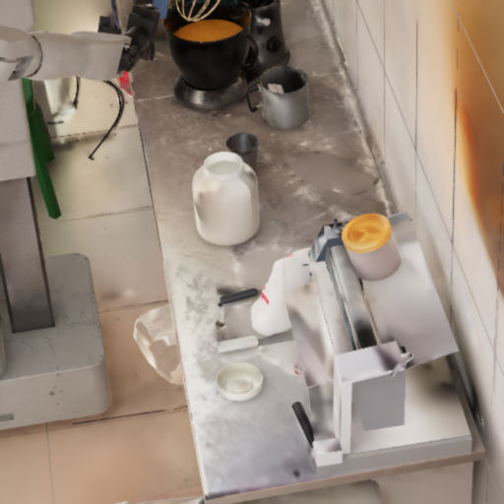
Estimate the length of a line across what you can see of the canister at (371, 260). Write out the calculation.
Physical span ≈ 10.1 cm
Edge pixels: (354, 266), (399, 251)
Span in the image = √((399 - 354)² + (266 - 251)²) = 47 px
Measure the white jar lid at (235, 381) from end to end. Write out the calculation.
Physical span ≈ 10.1 cm
Edge pixels: (215, 381), (262, 381)
Span in the image = 262 - 215 = 47 px
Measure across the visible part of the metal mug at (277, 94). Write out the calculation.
Physical span ≈ 16.3 cm
Edge pixels: (277, 66), (277, 128)
Span in the image = 128 - 66 = 62 px
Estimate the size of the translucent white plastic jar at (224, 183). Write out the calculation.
Physical span ≈ 21.8 cm
Edge pixels: (223, 151), (227, 244)
Span in the image = √((227 - 223)² + (244 - 151)²) = 93 px
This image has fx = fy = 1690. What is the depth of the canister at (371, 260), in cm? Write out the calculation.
Depth = focal length × physical span / span in the image = 1690 × 10.1 / 47 = 363.2 cm
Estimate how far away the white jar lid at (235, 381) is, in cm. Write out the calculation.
Depth = focal length × physical span / span in the image = 1690 × 10.1 / 47 = 363.2 cm
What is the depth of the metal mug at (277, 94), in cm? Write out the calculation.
Depth = focal length × physical span / span in the image = 1690 × 16.3 / 62 = 444.3 cm
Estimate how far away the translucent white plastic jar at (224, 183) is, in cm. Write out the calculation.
Depth = focal length × physical span / span in the image = 1690 × 21.8 / 93 = 396.2 cm
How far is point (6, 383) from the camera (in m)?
4.63
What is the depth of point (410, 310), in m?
3.46
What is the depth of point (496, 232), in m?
3.07
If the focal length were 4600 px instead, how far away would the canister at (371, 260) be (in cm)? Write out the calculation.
Depth = focal length × physical span / span in the image = 4600 × 10.1 / 47 = 988.5 cm
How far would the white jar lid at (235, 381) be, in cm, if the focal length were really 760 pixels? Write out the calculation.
Depth = focal length × physical span / span in the image = 760 × 10.1 / 47 = 163.3 cm
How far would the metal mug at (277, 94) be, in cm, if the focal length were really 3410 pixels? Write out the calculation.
Depth = focal length × physical span / span in the image = 3410 × 16.3 / 62 = 896.5 cm
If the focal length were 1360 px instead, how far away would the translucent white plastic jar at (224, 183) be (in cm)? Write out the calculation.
Depth = focal length × physical span / span in the image = 1360 × 21.8 / 93 = 318.8 cm
